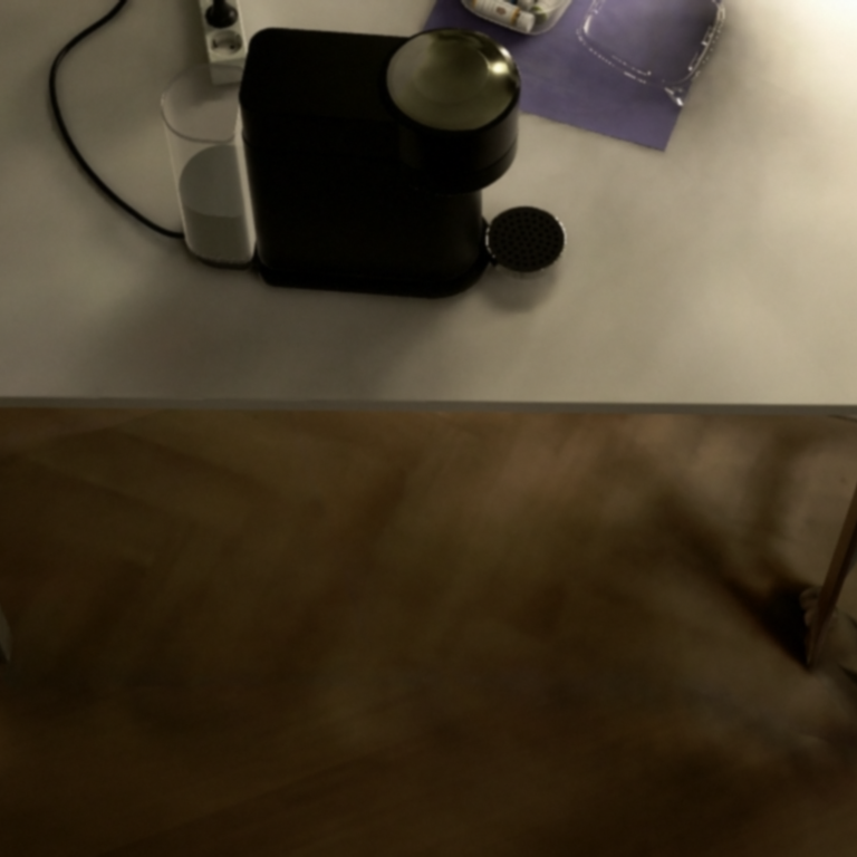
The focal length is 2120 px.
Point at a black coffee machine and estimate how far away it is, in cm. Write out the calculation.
Position in the image: (374, 127)
Edge pixels: (243, 148), (508, 168)
Size in pixels = sqrt((508 - 243)^2 + (168 - 148)^2) = 266 px
Actual size: about 27.2 cm
Depth = focal length * actual size / size in pixels = 2120 * 27.2 / 266 = 216.8 cm
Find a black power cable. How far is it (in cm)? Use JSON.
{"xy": [83, 164], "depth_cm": 241.9}
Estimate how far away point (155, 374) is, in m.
2.289
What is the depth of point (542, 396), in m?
2.293
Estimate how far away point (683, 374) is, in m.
2.314
